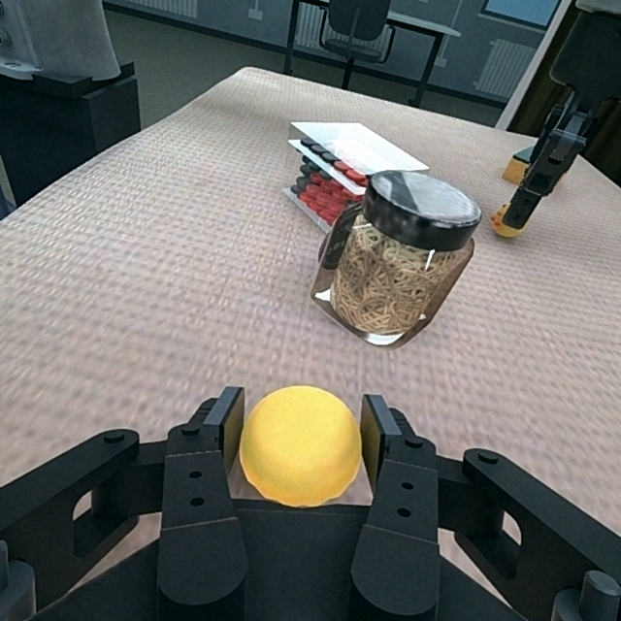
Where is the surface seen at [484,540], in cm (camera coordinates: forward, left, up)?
(10.1, -4.5, -5.9)

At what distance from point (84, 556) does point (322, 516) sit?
5.6 centimetres

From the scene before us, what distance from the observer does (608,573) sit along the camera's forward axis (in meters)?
0.07

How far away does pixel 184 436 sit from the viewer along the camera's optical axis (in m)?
0.11

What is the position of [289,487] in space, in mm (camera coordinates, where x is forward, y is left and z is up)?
(131, 7, -59)

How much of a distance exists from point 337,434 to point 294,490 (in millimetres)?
24

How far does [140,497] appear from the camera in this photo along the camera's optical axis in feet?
0.33

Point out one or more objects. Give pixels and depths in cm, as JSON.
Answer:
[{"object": "small yellow toy bird", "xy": [500, 227], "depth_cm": 41.3}, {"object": "glass jar", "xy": [360, 296], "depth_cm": 23.5}, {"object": "yellow dome", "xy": [306, 461], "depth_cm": 13.2}, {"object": "clear box", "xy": [324, 201], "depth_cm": 34.2}]

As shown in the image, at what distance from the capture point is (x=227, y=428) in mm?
121

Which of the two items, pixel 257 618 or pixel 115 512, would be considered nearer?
pixel 257 618

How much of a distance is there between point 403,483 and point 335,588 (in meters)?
0.03

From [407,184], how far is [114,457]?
0.666 feet

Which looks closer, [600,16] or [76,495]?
[76,495]

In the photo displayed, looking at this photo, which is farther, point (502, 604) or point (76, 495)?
point (76, 495)

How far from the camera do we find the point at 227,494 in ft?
0.24

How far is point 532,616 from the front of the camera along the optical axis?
0.267 feet

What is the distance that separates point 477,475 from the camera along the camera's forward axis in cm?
9.8

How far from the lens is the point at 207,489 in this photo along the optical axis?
0.246ft
